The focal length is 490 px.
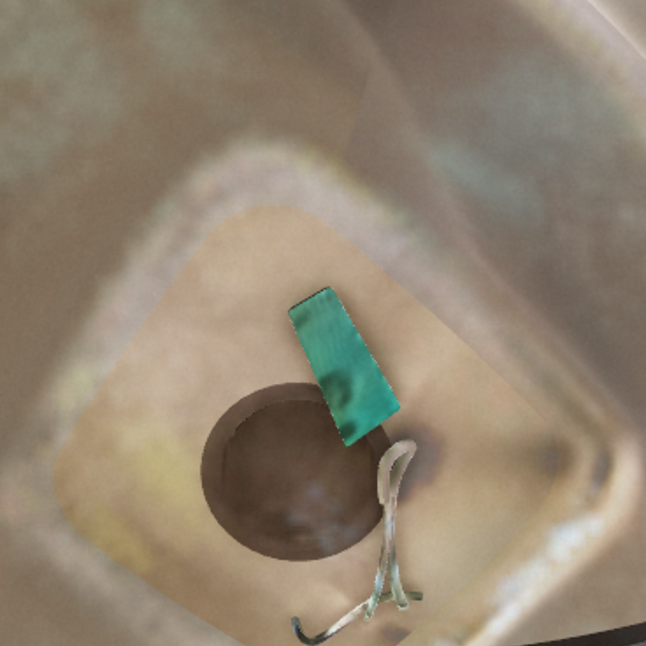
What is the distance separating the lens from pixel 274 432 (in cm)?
25.5

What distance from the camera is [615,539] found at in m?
0.21

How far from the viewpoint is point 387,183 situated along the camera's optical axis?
202mm

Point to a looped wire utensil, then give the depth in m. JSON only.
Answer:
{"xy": [392, 483], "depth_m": 0.232}

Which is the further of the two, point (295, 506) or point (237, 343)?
point (295, 506)

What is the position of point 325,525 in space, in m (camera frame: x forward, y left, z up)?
(0.258, -0.002, -0.113)

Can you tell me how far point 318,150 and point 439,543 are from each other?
0.21 metres

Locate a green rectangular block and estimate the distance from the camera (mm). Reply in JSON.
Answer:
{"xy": [348, 387], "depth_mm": 223}

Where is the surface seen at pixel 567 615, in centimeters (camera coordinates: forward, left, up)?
(19.9, -13.0, -14.7)

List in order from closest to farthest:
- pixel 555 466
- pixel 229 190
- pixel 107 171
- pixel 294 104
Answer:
pixel 107 171 < pixel 294 104 < pixel 229 190 < pixel 555 466

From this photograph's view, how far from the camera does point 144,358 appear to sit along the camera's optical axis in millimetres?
228

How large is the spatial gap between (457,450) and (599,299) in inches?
4.87

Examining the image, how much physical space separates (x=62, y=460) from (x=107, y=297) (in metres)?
0.10

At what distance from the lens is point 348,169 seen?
21.1 cm

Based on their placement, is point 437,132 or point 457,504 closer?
point 437,132

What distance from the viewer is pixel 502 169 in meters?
0.13

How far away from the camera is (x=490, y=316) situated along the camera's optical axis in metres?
0.23

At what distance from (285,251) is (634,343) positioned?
6.05 inches

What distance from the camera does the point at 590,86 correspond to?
77 mm
